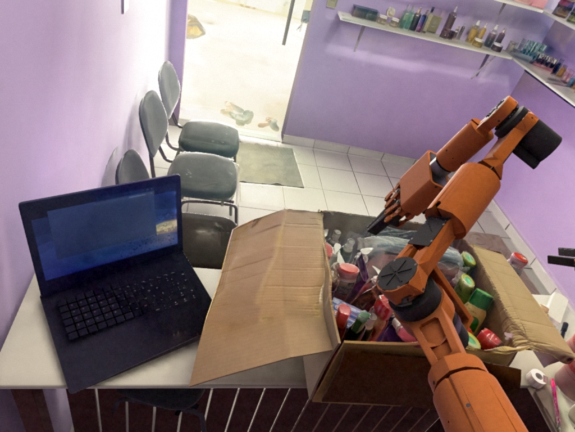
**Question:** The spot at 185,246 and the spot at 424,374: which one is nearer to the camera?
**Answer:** spot at 424,374

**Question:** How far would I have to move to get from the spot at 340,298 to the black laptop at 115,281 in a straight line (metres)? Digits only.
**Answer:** 0.540

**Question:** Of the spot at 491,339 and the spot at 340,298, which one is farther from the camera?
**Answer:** spot at 340,298

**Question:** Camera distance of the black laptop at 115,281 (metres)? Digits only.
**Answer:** 0.992

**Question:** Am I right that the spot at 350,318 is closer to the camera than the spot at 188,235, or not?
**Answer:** Yes

